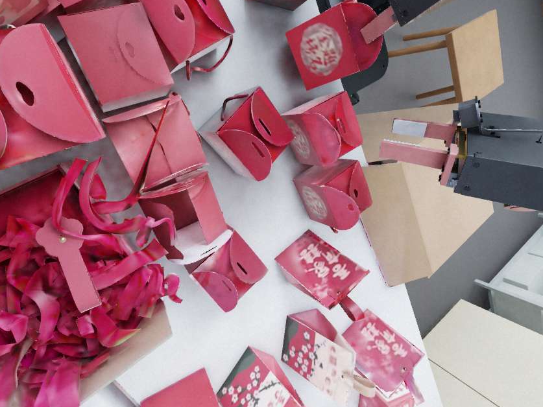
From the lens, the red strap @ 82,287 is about 29.2 centimetres away.
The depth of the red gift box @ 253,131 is 42.3 centimetres.
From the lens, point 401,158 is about 33.9 centimetres away.
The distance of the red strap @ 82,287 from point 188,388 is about 32.8 centimetres.
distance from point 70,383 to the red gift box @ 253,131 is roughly 34.6 centimetres
